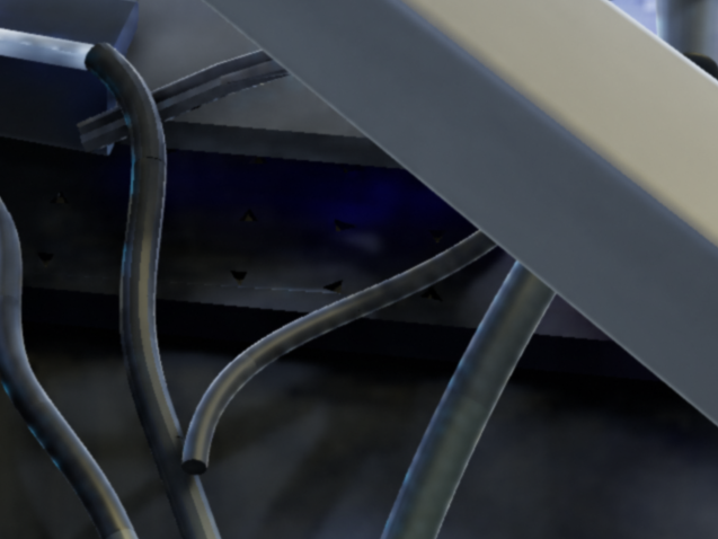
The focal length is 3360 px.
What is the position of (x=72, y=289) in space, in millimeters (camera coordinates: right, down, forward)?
(-74, 5, 869)

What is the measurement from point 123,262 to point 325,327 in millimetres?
52

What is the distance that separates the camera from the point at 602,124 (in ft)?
1.066

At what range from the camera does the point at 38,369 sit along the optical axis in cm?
86.4

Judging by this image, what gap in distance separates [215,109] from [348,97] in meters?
0.538

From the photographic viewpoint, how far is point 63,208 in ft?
2.934

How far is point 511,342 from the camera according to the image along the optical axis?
77.3 centimetres

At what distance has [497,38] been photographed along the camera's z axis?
0.335 m

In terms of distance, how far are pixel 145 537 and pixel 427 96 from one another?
0.489 meters

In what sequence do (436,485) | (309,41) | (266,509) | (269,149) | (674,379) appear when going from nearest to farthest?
(674,379), (309,41), (436,485), (266,509), (269,149)

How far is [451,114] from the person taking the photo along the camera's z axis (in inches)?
13.35

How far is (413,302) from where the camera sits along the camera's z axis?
0.873 m

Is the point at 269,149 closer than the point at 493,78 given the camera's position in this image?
No

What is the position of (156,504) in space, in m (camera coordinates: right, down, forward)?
(-0.050, 0.058, 0.828)

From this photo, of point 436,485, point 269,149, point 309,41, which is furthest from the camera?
point 269,149

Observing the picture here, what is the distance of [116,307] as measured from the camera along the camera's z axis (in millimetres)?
871

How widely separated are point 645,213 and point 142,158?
533 millimetres

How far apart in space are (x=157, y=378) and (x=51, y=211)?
0.340 ft

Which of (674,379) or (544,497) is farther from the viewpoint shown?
(544,497)

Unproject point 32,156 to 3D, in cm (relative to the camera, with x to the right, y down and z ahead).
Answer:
(-8.9, -3.1, 91.1)

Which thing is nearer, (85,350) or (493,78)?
(493,78)

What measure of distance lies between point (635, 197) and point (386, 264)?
565 mm

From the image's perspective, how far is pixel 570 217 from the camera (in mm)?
329
